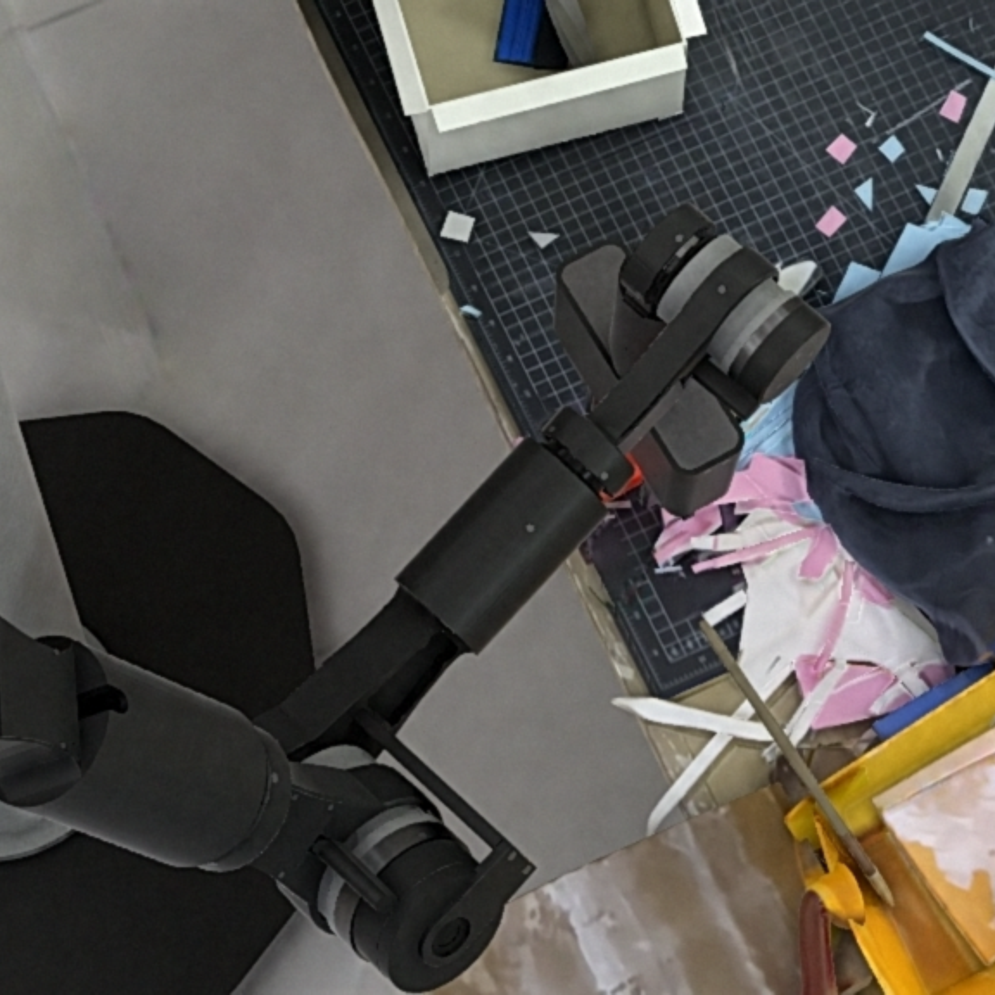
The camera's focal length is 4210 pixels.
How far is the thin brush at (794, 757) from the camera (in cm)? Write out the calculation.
True span ≈ 19.7 cm
Edges: (701, 620), (893, 904)
Apparent span = √((893 − 701)² + (904 − 620)²) = 343 px
Distance = focal length × true span / apparent span = 4210 × 19.7 / 343 = 241.8 cm
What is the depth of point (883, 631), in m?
2.467
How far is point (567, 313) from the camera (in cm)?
237.5
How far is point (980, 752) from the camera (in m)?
2.419
